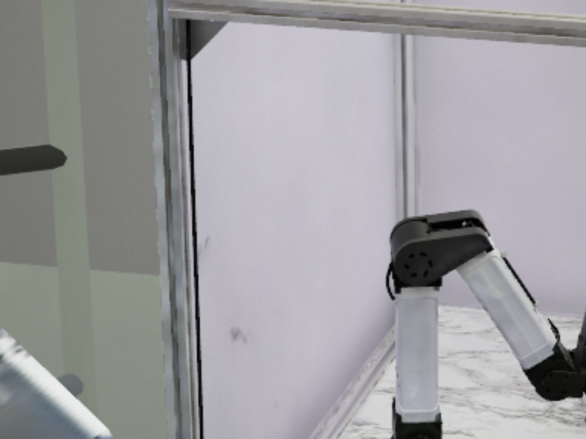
Input: camera to point column 170, row 221 distance pls
Use centimetres.
Output: 318
Input: What's the camera depth reading for point column 386, row 354? Use centimetres.
Output: 415
Input: the depth at point column 502, row 311? Use centimetres.
Output: 340
Input: how far between point column 173, row 395 and point column 502, row 311
Use centimetres.
Output: 46
